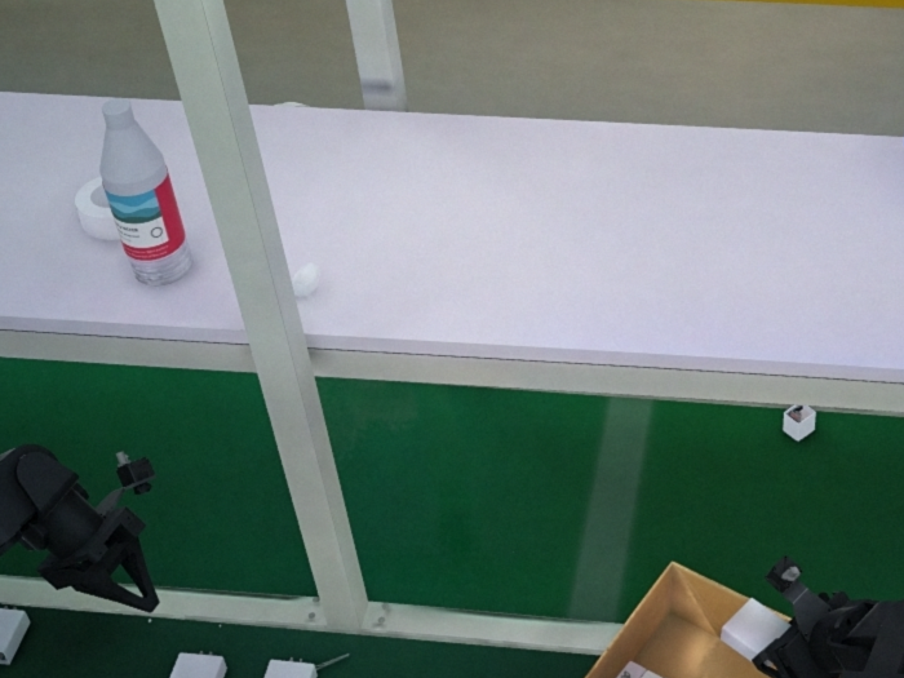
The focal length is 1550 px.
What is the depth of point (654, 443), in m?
2.089
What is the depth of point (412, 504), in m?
2.019
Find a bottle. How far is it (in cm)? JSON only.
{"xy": [141, 202], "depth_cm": 156.0}
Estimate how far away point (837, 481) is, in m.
2.036
